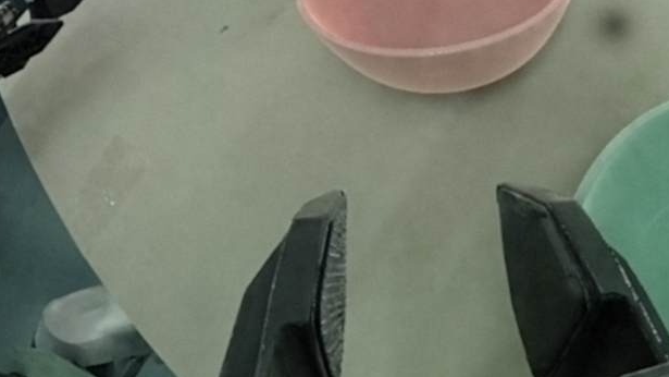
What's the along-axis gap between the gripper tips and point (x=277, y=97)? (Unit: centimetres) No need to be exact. ~13 cm
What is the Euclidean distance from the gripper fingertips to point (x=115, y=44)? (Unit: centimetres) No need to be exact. ~36 cm
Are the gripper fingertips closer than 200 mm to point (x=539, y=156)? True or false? true
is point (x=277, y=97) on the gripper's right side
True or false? false
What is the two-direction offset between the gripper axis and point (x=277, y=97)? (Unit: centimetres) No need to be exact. left: 7 cm, down: 2 cm
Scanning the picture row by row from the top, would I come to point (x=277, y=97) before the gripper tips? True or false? true
